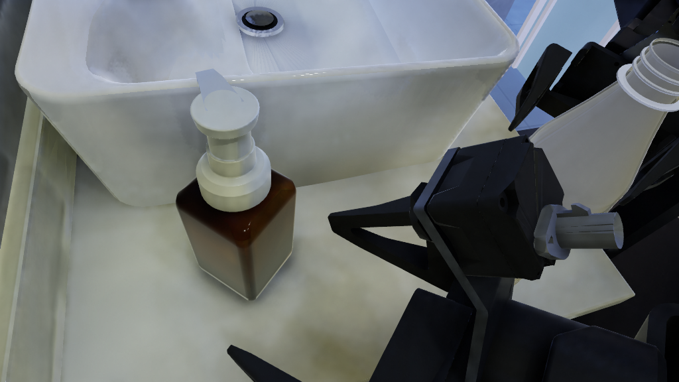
In terms of depth, which comes first from the camera: the spot at column 29, row 155 or the spot at column 424, row 252?
The spot at column 424, row 252
Tell me which of the spot at column 49, row 212 and the spot at column 41, row 329 is more distant from the lens.
The spot at column 49, row 212
Is the spot at column 379, row 315 further away from the camera than the spot at column 45, row 36?
Yes
The brown dispenser bottle located at column 262, row 235 from the spot at column 45, row 36, distance?
190 mm
